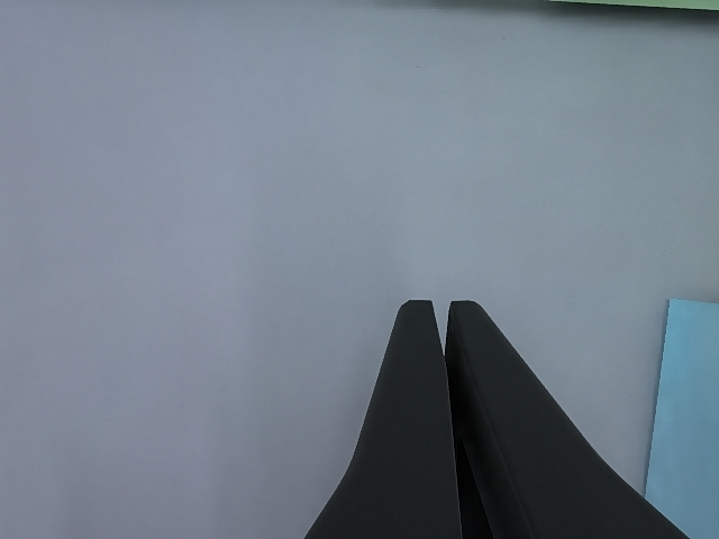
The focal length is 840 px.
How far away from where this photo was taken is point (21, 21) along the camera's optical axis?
16.4cm

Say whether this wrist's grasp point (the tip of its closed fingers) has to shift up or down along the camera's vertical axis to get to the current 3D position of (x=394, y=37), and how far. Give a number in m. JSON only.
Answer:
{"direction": "up", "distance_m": 0.053}

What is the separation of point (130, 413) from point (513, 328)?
7.7 cm

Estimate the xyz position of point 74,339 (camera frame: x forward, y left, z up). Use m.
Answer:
(0.164, 0.056, -0.014)

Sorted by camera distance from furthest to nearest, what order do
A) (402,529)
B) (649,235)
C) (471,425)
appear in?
(649,235) > (471,425) > (402,529)

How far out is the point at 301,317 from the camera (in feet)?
0.536

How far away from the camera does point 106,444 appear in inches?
6.45

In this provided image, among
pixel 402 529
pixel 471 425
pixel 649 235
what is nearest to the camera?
pixel 402 529

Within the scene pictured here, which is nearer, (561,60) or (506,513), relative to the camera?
(506,513)

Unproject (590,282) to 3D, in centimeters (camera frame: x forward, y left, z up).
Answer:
(16.2, -4.5, -0.3)

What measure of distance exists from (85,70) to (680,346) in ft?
0.416

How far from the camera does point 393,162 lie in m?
0.163

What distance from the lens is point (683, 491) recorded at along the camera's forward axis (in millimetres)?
159

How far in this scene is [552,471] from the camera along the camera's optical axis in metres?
0.061

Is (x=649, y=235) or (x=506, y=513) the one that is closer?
(x=506, y=513)

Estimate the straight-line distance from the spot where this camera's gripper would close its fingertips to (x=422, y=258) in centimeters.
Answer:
6.6

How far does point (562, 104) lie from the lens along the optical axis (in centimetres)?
16.3

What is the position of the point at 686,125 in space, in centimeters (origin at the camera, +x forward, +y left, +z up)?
(16.2, -6.3, 2.8)

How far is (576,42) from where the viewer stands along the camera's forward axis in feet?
0.534

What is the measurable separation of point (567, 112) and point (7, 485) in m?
0.132

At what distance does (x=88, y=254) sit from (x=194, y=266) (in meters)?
0.021

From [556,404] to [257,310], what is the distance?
0.327 ft

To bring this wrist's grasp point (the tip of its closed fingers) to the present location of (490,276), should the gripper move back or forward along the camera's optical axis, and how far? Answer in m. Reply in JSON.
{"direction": "forward", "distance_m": 0.065}

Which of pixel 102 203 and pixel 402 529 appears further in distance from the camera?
pixel 102 203

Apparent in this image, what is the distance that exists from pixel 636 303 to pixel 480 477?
0.099 metres

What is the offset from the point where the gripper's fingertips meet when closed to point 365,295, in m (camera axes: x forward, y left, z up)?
(0.065, 0.008, 0.003)

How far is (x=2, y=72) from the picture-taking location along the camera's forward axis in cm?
16.4
